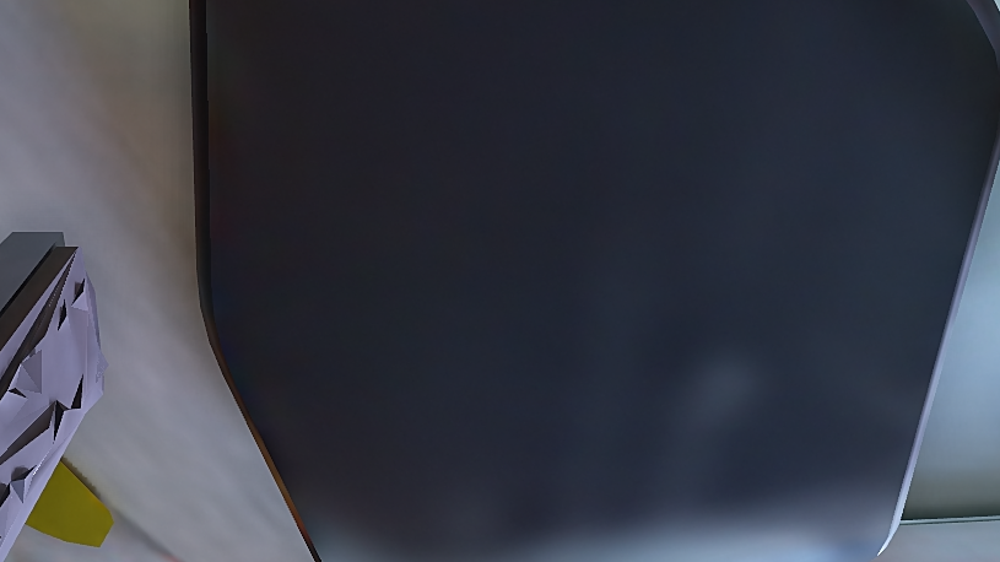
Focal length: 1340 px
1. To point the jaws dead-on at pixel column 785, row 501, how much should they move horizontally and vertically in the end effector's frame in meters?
right by 0.021 / down by 0.026
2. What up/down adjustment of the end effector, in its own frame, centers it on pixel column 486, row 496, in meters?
down by 0.025
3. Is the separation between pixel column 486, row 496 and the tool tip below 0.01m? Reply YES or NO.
NO
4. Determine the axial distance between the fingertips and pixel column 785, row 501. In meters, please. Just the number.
0.008
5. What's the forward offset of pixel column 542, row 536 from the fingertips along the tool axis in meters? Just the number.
0.009
